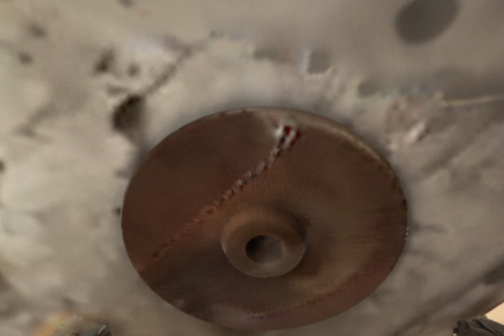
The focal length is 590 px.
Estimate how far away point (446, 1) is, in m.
0.094
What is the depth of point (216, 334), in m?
0.150
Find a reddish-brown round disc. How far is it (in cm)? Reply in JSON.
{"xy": [198, 217], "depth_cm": 11.9}
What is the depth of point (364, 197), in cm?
11.6
